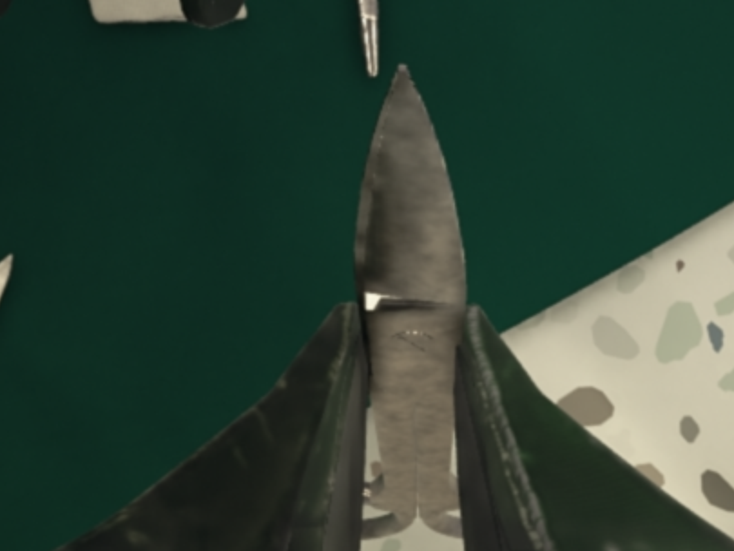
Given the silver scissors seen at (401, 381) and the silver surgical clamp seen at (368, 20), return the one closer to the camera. The silver scissors
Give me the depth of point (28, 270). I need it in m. 0.323 meters
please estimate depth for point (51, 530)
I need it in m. 0.305 meters
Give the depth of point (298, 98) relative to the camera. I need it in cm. 36.4 centimeters
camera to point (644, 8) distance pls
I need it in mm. 419 millimeters
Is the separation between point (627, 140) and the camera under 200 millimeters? Nope
